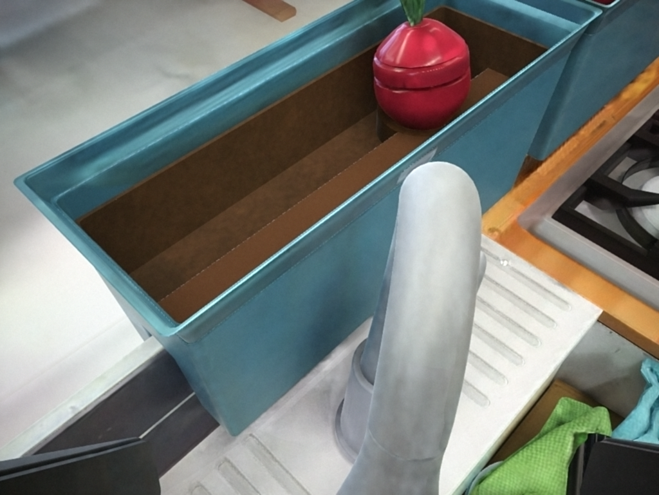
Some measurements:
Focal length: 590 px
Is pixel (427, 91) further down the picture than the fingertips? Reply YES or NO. NO
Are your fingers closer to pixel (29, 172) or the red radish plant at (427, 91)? Pixel (29, 172)
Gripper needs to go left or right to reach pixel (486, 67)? Right
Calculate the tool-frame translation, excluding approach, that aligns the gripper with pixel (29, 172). Left 119 mm, down 12 mm
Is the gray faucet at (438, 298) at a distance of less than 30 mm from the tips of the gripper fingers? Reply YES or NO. NO
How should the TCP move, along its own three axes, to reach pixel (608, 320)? Right 175 mm, down 154 mm, forward 251 mm
